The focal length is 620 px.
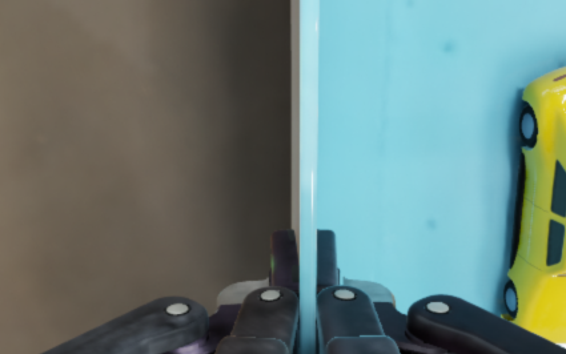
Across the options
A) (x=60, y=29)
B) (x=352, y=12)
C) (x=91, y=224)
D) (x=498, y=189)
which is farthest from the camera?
(x=91, y=224)

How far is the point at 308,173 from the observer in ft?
0.387

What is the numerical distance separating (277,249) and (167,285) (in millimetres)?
149

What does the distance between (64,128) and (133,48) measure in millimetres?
45

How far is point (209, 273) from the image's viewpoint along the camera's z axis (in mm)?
294

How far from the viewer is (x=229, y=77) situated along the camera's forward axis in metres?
0.269

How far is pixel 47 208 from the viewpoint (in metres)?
0.276

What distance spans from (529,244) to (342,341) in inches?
5.56

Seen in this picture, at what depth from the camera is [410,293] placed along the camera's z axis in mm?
241

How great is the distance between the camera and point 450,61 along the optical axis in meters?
0.215

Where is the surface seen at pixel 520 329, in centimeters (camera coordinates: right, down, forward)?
(4.5, 2.9, 11.5)

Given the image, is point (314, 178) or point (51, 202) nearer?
point (314, 178)

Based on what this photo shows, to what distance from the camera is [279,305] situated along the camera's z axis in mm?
126

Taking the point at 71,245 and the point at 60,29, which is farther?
the point at 71,245

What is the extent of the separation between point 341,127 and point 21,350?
19.0cm

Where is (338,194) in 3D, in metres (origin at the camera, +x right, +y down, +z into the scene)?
(0.020, 0.007, 0.226)

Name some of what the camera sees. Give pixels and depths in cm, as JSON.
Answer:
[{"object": "yellow toy car", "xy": [558, 218], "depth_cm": 20.6}]

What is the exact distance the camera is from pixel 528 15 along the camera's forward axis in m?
0.212
